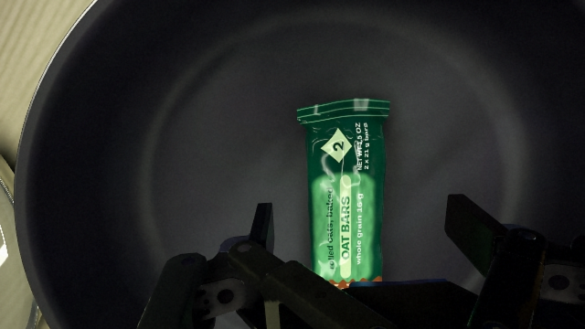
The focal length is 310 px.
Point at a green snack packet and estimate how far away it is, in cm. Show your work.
Position in the image: (349, 130)
Edges: (308, 193), (383, 193)
Span in the image = 383 - 308 = 75 px
True span ≈ 4.0 cm
Depth = focal length · true span / span in the image = 310 · 4.0 / 75 = 16.5 cm
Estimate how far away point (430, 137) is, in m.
0.181
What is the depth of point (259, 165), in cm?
18.5
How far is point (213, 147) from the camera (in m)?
0.182
